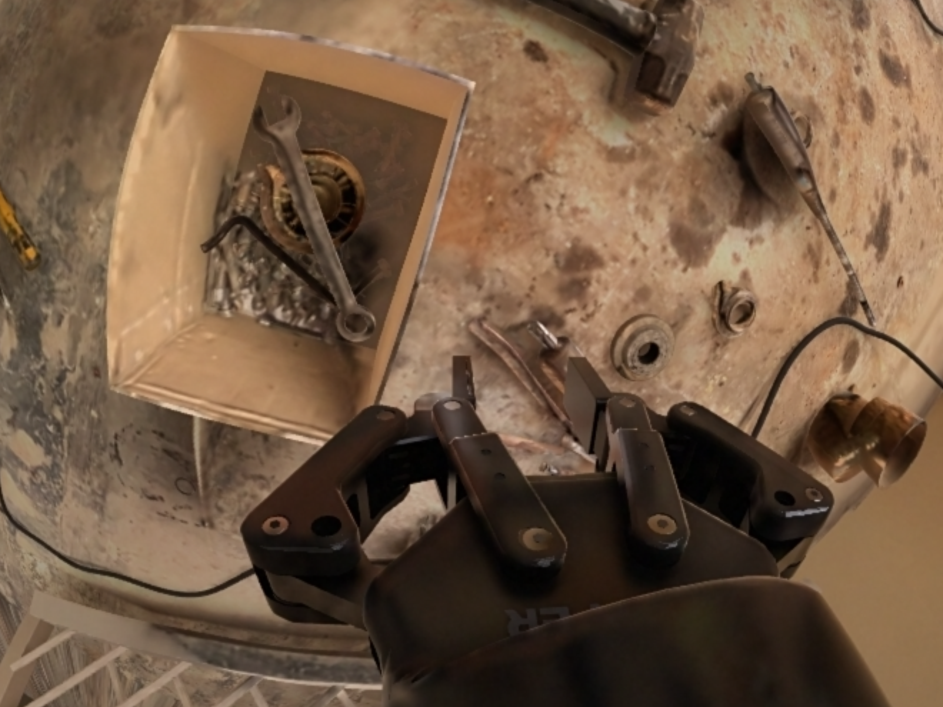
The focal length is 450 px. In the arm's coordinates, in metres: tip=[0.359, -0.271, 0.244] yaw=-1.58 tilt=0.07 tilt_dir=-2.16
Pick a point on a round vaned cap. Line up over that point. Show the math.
Round vaned cap: at (333, 182)
Spot straight below the gripper: (473, 275)
Offset right in the picture: about -0.090 m
Offset up in the picture: about 0.070 m
Picture right, in the arm's axes = (cos(yaw), sin(yaw)) = (cos(-1.58), sin(-1.58)) = (-0.009, -1.000)
Picture up, in the arm's axes = (-sin(yaw), cos(yaw)) = (1.000, -0.009)
Move = offset right * picture right + offset up * picture up = -0.090 * (-0.009, -1.000) + 0.070 * (1.000, -0.009) = (0.071, 0.089) m
New position = tip + move = (0.359, -0.271) + (0.071, 0.089) = (0.430, -0.182) m
Length of the move = sqrt(0.071^2 + 0.089^2) = 0.114 m
Lined up to begin with (within 0.02 m)? 0.114 >= 0.02, so no
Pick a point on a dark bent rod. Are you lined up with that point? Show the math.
Dark bent rod: at (216, 242)
Spot straight below the gripper: (473, 275)
Offset right in the picture: about -0.165 m
Offset up in the picture: about 0.039 m
Picture right, in the arm's axes = (cos(yaw), sin(yaw)) = (cos(-1.58), sin(-1.58)) = (-0.009, -1.000)
Picture up, in the arm's axes = (-sin(yaw), cos(yaw)) = (1.000, -0.009)
Move = offset right * picture right + offset up * picture up = -0.165 * (-0.009, -1.000) + 0.039 * (1.000, -0.009) = (0.040, 0.165) m
New position = tip + move = (0.359, -0.271) + (0.040, 0.165) = (0.399, -0.106) m
Length of the move = sqrt(0.040^2 + 0.165^2) = 0.170 m
Lined up (within 0.02 m)? 0.170 >= 0.02, so no
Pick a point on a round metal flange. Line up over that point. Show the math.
Round metal flange: at (646, 324)
Spot straight below the gripper: (473, 275)
Offset right in the picture: about 0.139 m
Offset up in the picture: about -0.036 m
Picture right, in the arm's axes = (cos(yaw), sin(yaw)) = (cos(-1.58), sin(-1.58)) = (-0.009, -1.000)
Picture up, in the arm's axes = (-sin(yaw), cos(yaw)) = (1.000, -0.009)
Move = offset right * picture right + offset up * picture up = 0.139 * (-0.009, -1.000) + (-0.036) * (1.000, -0.009) = (-0.037, -0.139) m
New position = tip + move = (0.359, -0.271) + (-0.037, -0.139) = (0.322, -0.410) m
Length of the move = sqrt((-0.037)^2 + (-0.139)^2) = 0.144 m
Lined up to begin with (within 0.02 m)? 0.144 >= 0.02, so no
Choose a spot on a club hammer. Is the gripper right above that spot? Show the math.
Club hammer: at (647, 87)
Spot straight below the gripper: (473, 275)
Offset right in the picture: about 0.109 m
Offset up in the picture: about 0.139 m
Picture right, in the arm's axes = (cos(yaw), sin(yaw)) = (cos(-1.58), sin(-1.58)) = (-0.009, -1.000)
Picture up, in the arm's axes = (-sin(yaw), cos(yaw)) = (1.000, -0.009)
Move = offset right * picture right + offset up * picture up = 0.109 * (-0.009, -1.000) + 0.139 * (1.000, -0.009) = (0.138, -0.110) m
New position = tip + move = (0.359, -0.271) + (0.138, -0.110) = (0.497, -0.381) m
Length of the move = sqrt(0.138^2 + (-0.110)^2) = 0.176 m
Lined up (within 0.02 m)? 0.176 >= 0.02, so no
